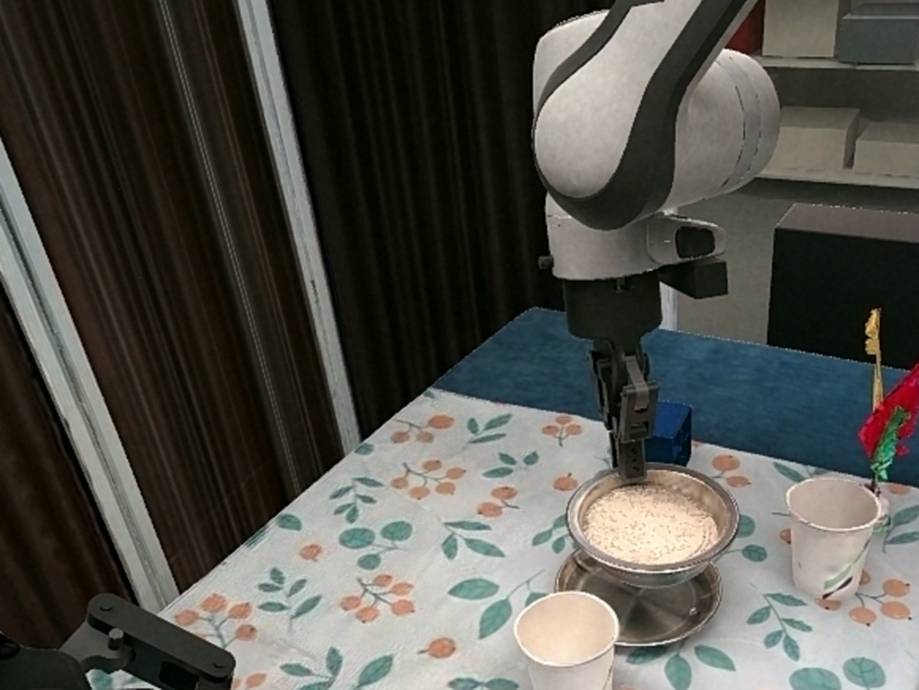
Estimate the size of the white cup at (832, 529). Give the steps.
Actual span ~ 10.0 cm
Opposite edges: (832, 476), (832, 599)
Span in pixels = 599 - 476 = 123 px
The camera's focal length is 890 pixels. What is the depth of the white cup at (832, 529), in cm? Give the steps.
Depth = focal length * actual span / span in pixels = 890 * 10.0 / 123 = 72.4 cm
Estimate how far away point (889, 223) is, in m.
2.221
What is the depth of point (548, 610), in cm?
64.6
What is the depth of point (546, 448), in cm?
94.7
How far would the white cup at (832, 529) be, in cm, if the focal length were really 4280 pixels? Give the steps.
Depth = focal length * actual span / span in pixels = 4280 * 10.0 / 123 = 348.0 cm
